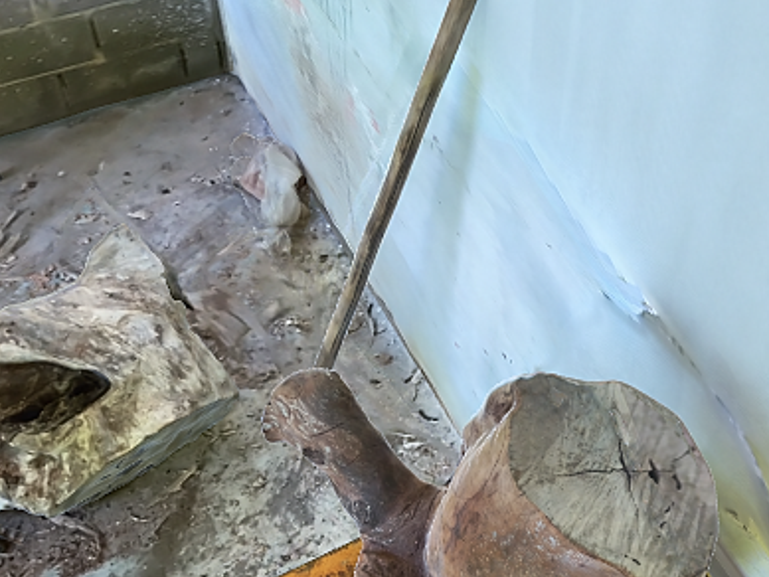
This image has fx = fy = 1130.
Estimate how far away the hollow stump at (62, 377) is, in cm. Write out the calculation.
True size ≈ 48.7 cm
Opposite edges: (22, 302), (119, 485)
Apparent size = √((119 - 22)² + (485 - 302)²) = 207 px
Distance = focal length × true size / apparent size = 1130 × 48.7 / 207 = 265.9 cm
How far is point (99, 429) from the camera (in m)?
2.505
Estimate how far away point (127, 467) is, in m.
2.614
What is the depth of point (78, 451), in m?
2.500
